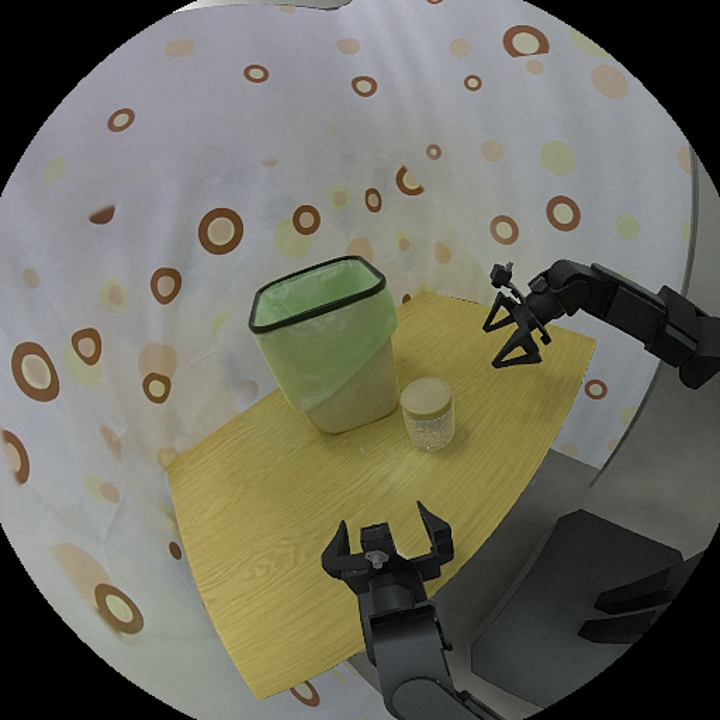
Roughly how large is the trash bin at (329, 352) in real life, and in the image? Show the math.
Real size ≈ 34.8 cm
Edge pixels: (304, 268), (362, 427)
Apparent size = √((362 - 304)² + (427 - 268)²) = 169 px
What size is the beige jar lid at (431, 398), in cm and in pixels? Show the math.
Real size ≈ 8.0 cm
Edge pixels: (402, 404), (452, 394)
Apparent size = √((452 - 402)² + (404 - 394)²) = 51 px
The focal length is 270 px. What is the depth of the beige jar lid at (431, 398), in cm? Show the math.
Depth = focal length · real size / apparent size = 270 · 8.0 / 51 = 42.4 cm
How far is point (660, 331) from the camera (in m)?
0.235
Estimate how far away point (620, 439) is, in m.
0.607
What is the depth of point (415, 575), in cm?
21.2
